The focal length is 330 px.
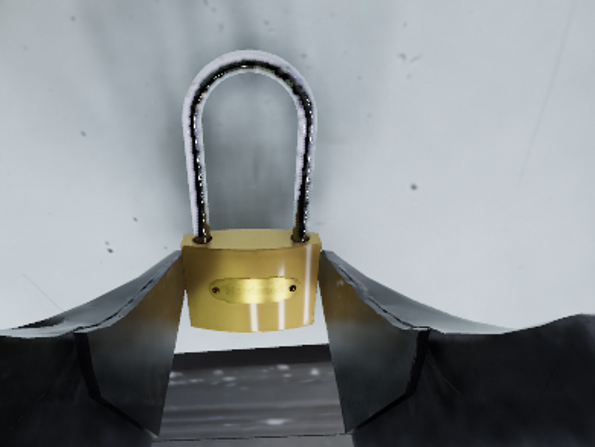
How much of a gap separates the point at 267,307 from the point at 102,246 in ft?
0.314

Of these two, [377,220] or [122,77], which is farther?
[377,220]

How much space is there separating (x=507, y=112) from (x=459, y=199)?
0.041m

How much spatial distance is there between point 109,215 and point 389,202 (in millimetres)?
138

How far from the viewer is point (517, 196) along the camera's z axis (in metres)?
0.165

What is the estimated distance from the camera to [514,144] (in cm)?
15.2

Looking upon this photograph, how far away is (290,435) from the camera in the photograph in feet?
0.844

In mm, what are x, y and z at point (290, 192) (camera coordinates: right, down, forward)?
(-4, -15, 156)

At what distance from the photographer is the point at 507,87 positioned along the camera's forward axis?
0.457 feet

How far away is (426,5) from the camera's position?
0.401 ft

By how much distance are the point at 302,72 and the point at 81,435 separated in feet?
0.427

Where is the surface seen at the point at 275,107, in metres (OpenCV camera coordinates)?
(-0.010, -0.048, 0.136)

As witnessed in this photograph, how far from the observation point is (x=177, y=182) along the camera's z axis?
0.149 m

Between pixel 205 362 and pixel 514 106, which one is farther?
pixel 205 362

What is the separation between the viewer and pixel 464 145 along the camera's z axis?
5.92 inches

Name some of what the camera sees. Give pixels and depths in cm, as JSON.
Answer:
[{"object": "brass padlock", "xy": [278, 299], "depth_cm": 14.1}]

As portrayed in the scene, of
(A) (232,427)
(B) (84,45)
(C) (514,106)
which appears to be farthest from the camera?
(A) (232,427)

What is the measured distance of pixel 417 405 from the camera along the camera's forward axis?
0.070m
